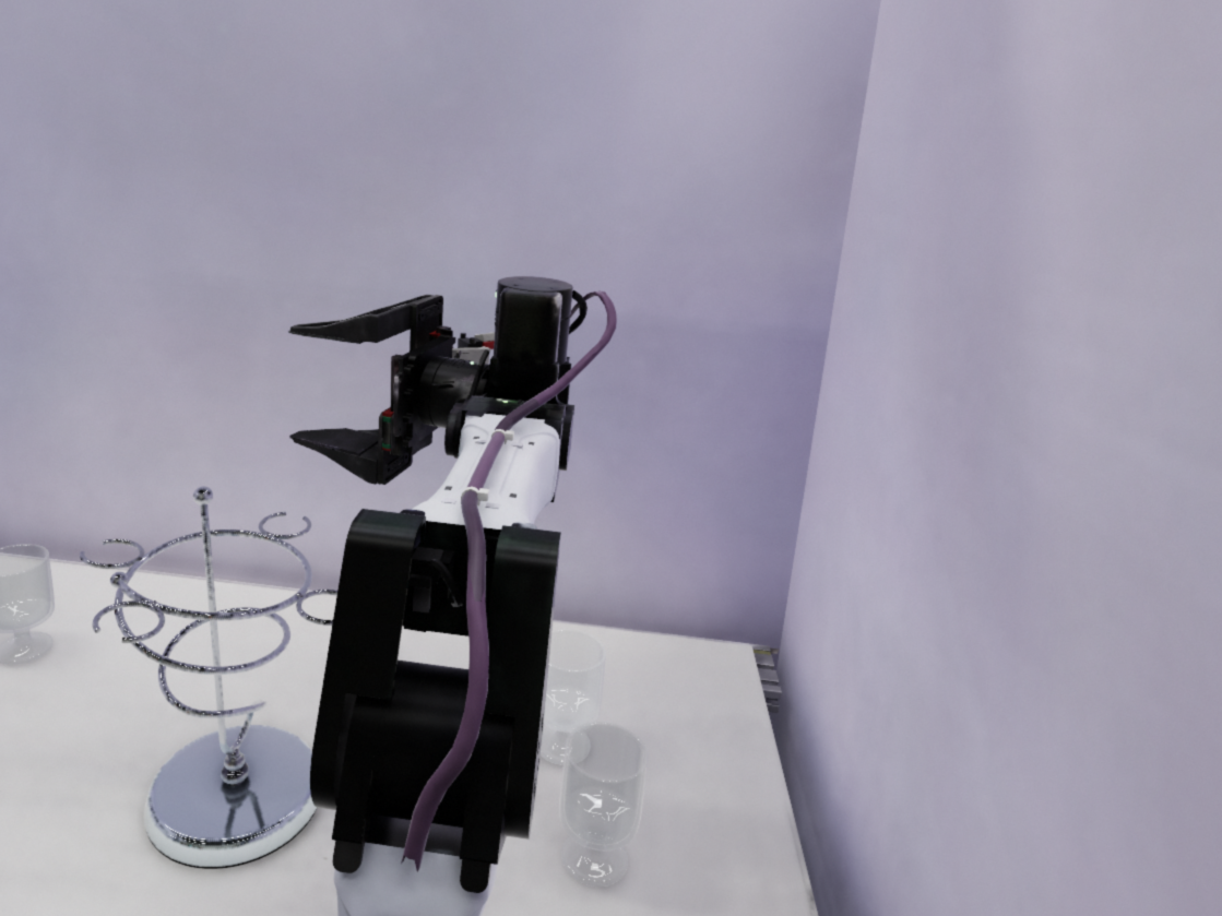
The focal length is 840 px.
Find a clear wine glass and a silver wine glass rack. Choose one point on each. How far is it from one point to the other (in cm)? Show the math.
Clear wine glass: pixel (617, 786), depth: about 65.7 cm
Silver wine glass rack: pixel (239, 773), depth: about 74.4 cm
Gap across the image: about 32.7 cm
Depth gap = 74.4 - 65.7 = 8.7 cm
Total distance = sqrt(gap across the image^2 + depth gap^2) = sqrt(32.7^2 + 8.7^2) = 33.8 cm
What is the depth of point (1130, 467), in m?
0.380
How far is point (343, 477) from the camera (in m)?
1.047
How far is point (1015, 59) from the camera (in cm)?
52.5
